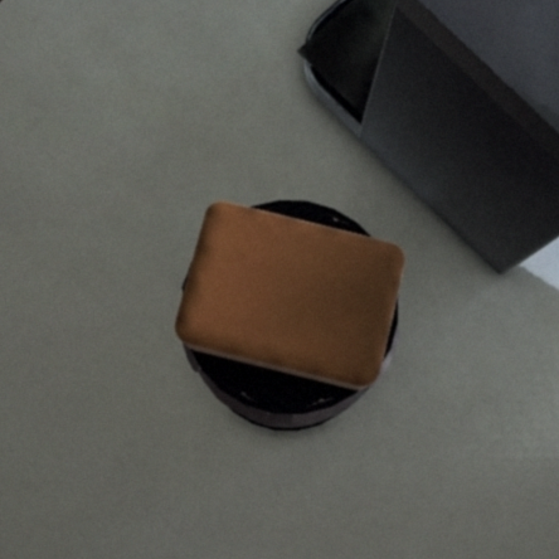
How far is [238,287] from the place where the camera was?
0.551 metres

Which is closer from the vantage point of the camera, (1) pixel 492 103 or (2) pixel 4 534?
(1) pixel 492 103

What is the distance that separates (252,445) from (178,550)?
12.9 cm

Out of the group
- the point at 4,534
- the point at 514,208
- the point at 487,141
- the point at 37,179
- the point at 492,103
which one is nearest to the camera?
the point at 492,103

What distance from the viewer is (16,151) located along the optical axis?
93.1cm

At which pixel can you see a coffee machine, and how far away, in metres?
(536, 0), 0.605 metres

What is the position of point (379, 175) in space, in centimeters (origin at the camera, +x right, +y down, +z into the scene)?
(11.1, -11.5, 92.5)

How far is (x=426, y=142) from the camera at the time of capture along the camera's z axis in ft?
2.588

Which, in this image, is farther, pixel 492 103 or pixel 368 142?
pixel 368 142

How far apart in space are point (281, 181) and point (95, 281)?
22.8cm

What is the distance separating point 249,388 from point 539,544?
1.407 feet

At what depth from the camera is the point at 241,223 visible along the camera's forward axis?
55.9cm

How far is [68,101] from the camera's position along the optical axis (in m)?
0.942

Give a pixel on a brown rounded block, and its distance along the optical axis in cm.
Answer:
[238,295], 55.0 cm

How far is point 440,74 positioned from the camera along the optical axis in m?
0.666

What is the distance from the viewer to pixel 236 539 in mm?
854

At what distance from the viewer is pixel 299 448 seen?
2.855ft

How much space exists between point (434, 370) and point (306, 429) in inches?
5.92

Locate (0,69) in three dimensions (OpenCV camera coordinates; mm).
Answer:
(-308, -232, 949)
